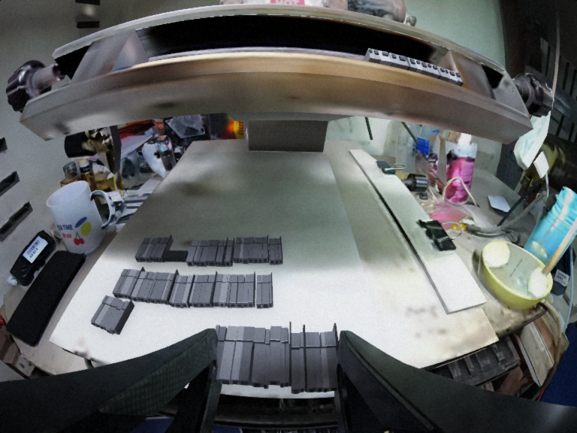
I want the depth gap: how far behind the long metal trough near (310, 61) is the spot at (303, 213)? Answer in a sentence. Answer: It's 15.8cm farther away.
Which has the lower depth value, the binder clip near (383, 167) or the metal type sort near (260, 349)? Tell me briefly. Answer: Should be the metal type sort.
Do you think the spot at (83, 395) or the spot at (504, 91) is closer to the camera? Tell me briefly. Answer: the spot at (83, 395)
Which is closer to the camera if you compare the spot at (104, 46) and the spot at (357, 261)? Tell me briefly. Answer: Should be the spot at (104, 46).
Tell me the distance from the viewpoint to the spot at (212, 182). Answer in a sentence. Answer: I'd estimate 27.4cm.
